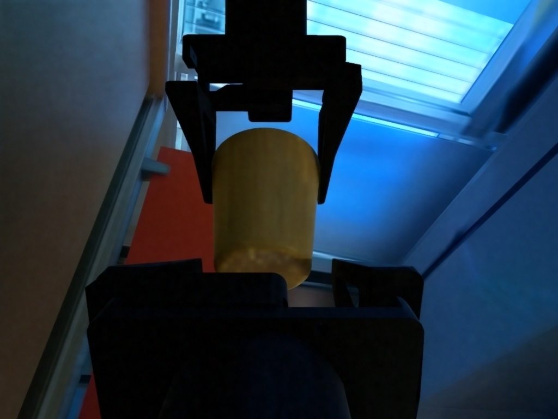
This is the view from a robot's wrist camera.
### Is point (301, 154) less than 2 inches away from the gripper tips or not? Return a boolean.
False

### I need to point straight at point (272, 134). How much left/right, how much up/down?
0.1 inches right, 3.0 inches up.

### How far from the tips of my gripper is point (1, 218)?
14.6 inches.

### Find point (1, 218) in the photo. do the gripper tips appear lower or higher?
Lower.

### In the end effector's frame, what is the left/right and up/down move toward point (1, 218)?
12.3 inches left, 1.3 inches down.

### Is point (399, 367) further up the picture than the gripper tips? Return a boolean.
False.

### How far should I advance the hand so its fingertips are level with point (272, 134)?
1.2 inches.

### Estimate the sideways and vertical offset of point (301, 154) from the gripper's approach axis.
0.8 inches right, 2.5 inches up.

